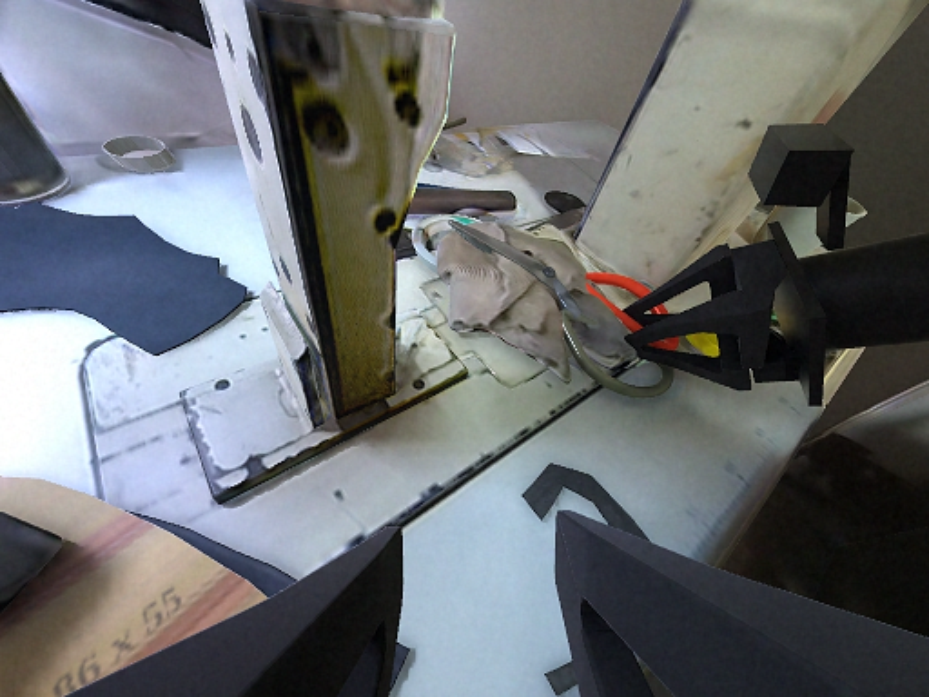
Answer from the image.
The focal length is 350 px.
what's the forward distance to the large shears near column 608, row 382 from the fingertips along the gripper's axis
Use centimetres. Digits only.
16.7
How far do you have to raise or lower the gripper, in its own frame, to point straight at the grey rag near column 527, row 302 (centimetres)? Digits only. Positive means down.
-5.1
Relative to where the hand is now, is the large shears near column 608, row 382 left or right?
right
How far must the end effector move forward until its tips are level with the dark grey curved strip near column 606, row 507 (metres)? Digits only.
0.118
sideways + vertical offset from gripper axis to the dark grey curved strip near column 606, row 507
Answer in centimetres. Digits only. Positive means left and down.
-7.5, 6.1
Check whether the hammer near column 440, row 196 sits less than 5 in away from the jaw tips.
no
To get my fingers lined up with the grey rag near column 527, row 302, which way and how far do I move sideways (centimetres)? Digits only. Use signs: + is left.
-4.1
